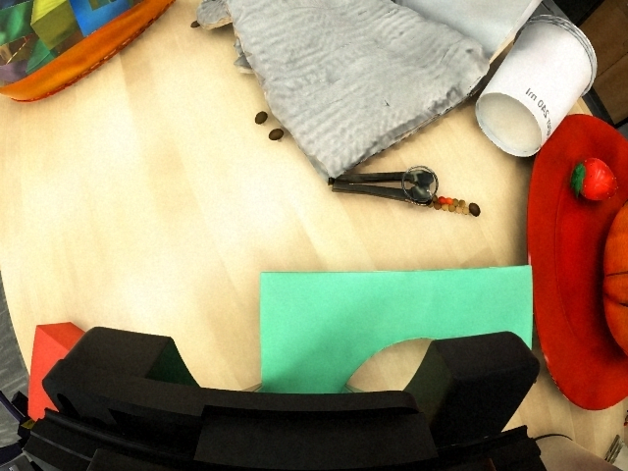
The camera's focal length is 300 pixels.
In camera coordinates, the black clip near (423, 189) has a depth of 179 millimeters.
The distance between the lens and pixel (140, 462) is 24 millimeters.
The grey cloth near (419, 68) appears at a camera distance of 184 millimeters.
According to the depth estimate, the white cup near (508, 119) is 168 millimeters from the camera.
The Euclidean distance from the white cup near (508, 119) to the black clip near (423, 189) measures 83 millimeters.
